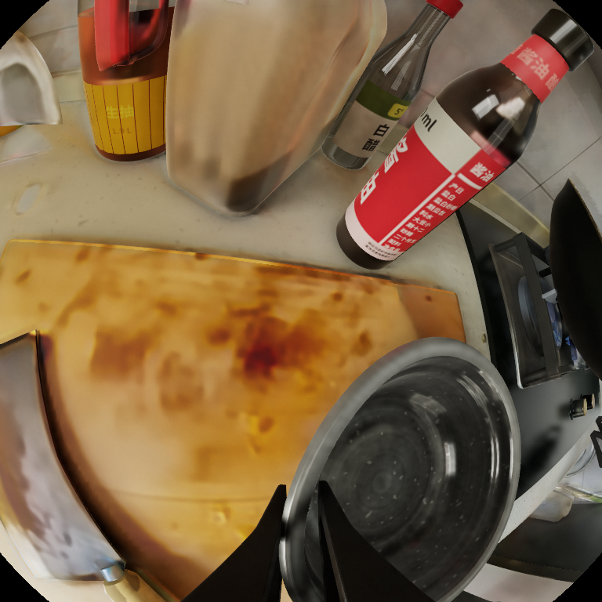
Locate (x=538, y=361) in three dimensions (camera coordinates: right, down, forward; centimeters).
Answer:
(35.0, 9.0, 28.4)

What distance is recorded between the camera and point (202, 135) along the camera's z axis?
144mm

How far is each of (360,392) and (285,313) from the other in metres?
0.09

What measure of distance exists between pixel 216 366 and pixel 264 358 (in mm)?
30

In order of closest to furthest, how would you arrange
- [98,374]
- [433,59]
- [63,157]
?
[98,374] → [63,157] → [433,59]

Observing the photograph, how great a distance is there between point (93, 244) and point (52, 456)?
14.2 centimetres

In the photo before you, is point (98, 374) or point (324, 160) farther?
point (324, 160)

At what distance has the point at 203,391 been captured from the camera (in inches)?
5.67

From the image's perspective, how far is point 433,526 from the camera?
135mm

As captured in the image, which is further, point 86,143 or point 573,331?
point 573,331

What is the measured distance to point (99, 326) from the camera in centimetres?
13.3

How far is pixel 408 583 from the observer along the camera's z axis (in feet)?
0.12

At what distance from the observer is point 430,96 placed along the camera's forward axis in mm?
244

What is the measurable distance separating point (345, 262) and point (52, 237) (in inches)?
10.08

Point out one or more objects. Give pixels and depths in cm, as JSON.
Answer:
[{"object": "dark soy sauce bottle", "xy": [441, 152], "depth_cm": 12.3}, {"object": "clear bottle", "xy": [378, 113], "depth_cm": 21.0}, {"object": "burner pan support", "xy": [549, 371], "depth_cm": 22.3}]

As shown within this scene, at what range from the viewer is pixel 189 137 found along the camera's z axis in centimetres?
14.9

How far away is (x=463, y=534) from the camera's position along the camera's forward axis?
113mm

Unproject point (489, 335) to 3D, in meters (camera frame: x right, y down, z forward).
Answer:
(0.227, 0.042, 0.269)
